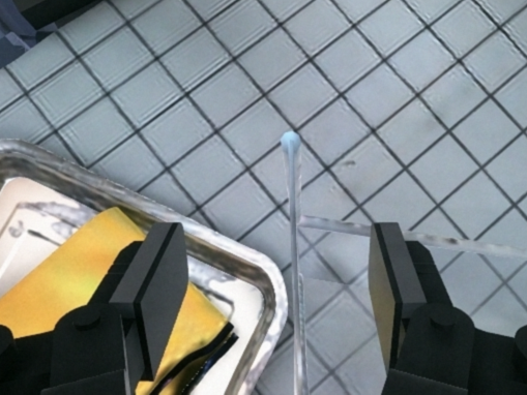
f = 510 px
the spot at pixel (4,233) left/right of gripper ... left
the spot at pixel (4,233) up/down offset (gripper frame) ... 11cm down
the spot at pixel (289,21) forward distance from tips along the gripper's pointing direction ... 32cm
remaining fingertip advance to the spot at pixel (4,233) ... 20cm
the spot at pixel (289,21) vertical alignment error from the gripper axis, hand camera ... 2cm up
